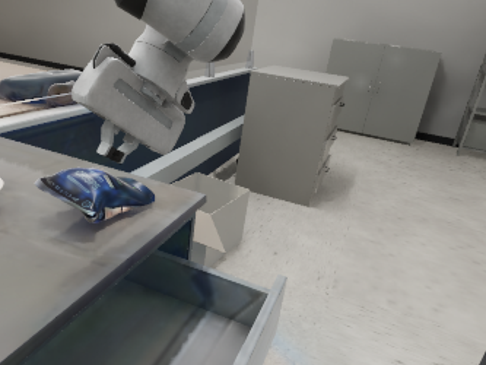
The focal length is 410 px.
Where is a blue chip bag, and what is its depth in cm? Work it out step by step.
Pixel: (113, 199)
Endpoints: (42, 177), (135, 208)
Size in the image = sqrt((135 - 42)**2 + (208 - 177)**2) = 98 px
Physical size ~ 16.2 cm
Depth = focal length * physical size / size in the image = 410 * 16.2 / 98 = 67.8 cm
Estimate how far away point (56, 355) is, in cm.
70.6
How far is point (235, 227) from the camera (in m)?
2.320
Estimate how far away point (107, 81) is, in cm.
53.2
